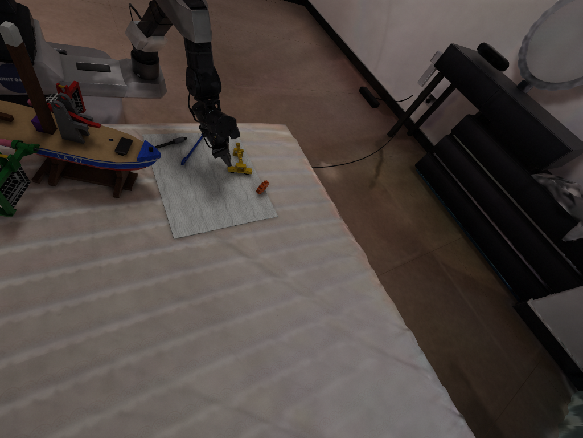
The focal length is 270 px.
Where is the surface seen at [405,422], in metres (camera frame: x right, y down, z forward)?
(0.294, 0.523, 0.693)

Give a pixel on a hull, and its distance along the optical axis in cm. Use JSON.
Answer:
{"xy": [66, 154], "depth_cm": 61.4}

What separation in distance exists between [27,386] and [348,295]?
0.75 metres

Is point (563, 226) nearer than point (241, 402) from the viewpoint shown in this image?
No

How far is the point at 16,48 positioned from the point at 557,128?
2352mm

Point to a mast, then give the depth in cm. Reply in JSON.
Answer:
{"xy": [22, 61], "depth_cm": 49.3}

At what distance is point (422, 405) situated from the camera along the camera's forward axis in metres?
0.73

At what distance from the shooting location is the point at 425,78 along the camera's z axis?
2.01 meters

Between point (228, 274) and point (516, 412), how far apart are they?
1602 millimetres

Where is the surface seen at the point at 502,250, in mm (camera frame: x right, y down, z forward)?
(1395, 209, 1777)

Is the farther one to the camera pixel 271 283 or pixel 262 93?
pixel 262 93

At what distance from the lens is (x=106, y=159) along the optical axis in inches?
25.20

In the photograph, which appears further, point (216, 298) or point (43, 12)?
point (43, 12)

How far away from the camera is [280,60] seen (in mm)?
2388

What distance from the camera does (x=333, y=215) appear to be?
1.01m

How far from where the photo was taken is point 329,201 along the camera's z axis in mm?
1045

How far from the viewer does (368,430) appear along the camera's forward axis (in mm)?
650

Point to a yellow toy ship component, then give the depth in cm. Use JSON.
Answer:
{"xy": [240, 150], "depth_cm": 95.7}

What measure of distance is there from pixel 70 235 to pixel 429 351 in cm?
151.3

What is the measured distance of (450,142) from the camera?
1.92 meters
